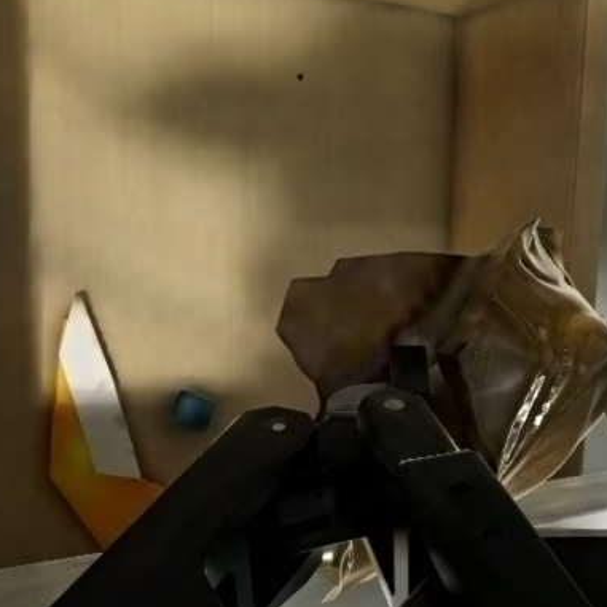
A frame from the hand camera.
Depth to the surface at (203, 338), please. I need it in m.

I'd estimate 0.379 metres.

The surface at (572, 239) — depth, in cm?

Depth: 33.0 centimetres.

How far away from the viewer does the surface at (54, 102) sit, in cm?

Close to 34.3 centimetres.

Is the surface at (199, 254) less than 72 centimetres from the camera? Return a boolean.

true

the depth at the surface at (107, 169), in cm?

Approximately 35.4 centimetres.

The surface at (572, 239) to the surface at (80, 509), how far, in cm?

roughly 26.2 centimetres

